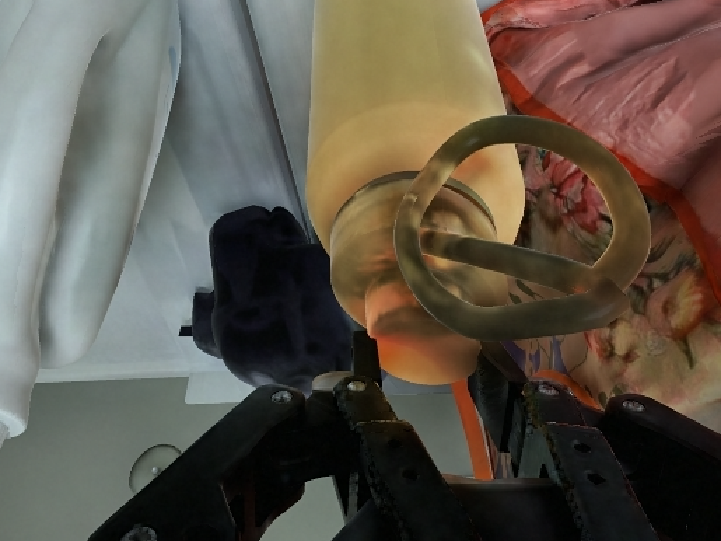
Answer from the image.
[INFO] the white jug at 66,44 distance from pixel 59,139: 45 mm
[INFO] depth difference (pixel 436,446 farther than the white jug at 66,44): 702 mm
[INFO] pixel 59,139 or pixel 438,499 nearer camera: pixel 438,499
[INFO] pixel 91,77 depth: 258 mm
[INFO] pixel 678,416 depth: 119 mm
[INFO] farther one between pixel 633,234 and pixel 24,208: pixel 24,208
